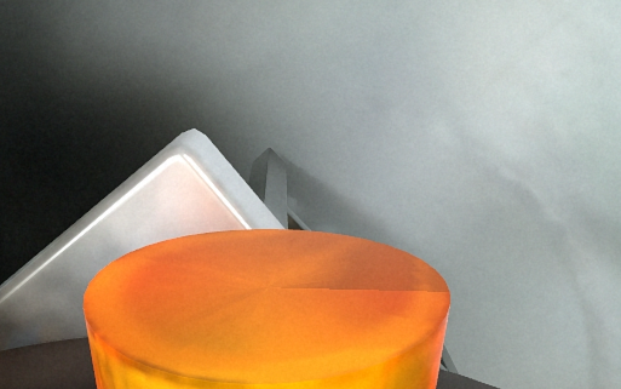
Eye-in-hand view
Prompt: Compute the norm of the vector from point x=368, y=291 to point x=352, y=250. [mm] Tell me briefly.
Response: The Euclidean distance from point x=368, y=291 to point x=352, y=250 measures 14 mm.

Prompt: Compute the norm of the vector from point x=199, y=348 to point x=235, y=276. [mm] Tell me briefly.
Response: The Euclidean distance from point x=199, y=348 to point x=235, y=276 measures 19 mm.

Prompt: Compute the norm of the vector from point x=149, y=284 to point x=366, y=321. [mm] Tell me briefly.
Response: The Euclidean distance from point x=149, y=284 to point x=366, y=321 measures 28 mm.

Prompt: Please identify which of point x=366, y=321 and point x=352, y=250 is nearest the camera. Use a full sentence.
Response: In the depth comparison of point x=366, y=321 and point x=352, y=250, the closer one is point x=366, y=321.

Prompt: What distance separates point x=122, y=268 from the camera in mm? Tell me briefly.
Response: The distance between the lens and point x=122, y=268 is 98 mm.

Prompt: How far does the camera sit from point x=199, y=348 in mm? Tell me briefly.
Response: Looking through the camera, point x=199, y=348 is about 77 mm away.

Prompt: Estimate the distance between the camera and point x=235, y=276. [mm] Use a full sentence.
Response: Relative to the camera, point x=235, y=276 sits at a depth of 96 mm.

